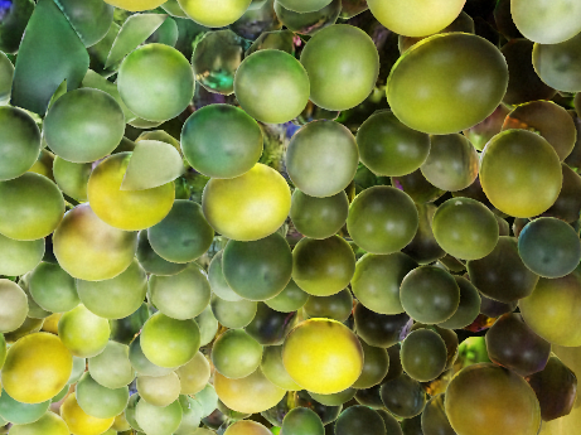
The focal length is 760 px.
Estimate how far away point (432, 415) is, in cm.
25.7
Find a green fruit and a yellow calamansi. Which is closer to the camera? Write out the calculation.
Green fruit: pixel (80, 126), depth ≈ 18.9 cm
Yellow calamansi: pixel (24, 370), depth ≈ 26.1 cm
Comparison: 18.9 < 26.1
Closer to the camera: green fruit
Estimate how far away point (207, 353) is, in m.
0.304
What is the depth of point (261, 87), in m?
0.187
